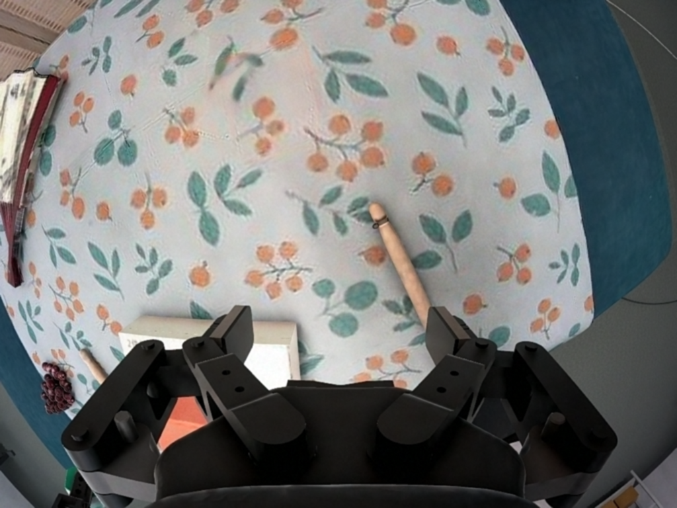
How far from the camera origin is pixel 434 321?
13.4cm

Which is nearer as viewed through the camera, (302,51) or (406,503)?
(406,503)

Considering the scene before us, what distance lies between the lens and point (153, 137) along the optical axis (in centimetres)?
28.3

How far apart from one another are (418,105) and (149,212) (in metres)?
0.31

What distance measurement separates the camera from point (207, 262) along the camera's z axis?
0.31 metres

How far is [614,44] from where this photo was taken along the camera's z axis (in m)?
0.25

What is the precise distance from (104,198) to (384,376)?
400 millimetres

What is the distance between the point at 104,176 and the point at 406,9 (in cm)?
39.3

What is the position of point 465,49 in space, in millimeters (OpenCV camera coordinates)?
(135, -218, 264)

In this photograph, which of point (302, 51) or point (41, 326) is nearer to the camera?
point (302, 51)

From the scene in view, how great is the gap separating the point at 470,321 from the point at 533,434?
28.7cm

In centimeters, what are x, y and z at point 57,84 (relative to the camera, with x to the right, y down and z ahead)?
(-36.4, -21.9, 24.3)

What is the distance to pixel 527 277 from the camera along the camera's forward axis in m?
0.32

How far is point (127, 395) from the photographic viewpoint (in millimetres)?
66

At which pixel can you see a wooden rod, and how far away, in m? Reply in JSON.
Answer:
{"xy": [410, 280], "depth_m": 0.301}

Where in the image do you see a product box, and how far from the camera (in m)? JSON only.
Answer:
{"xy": [175, 322], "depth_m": 0.315}

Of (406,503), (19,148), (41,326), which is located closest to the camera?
(406,503)

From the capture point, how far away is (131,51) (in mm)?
258

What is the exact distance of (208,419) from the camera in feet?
0.28
